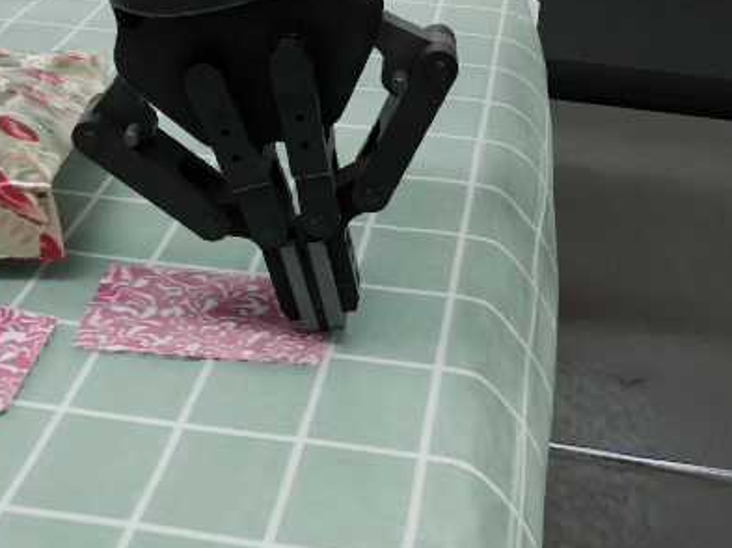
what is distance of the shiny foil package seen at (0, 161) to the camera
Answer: approx. 44.5 cm
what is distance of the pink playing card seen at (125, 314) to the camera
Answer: approx. 43.7 cm
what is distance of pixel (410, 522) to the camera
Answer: approx. 35.2 cm
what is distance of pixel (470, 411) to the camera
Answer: approx. 40.0 cm
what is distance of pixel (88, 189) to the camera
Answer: approx. 52.2 cm
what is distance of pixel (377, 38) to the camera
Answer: approx. 37.5 cm
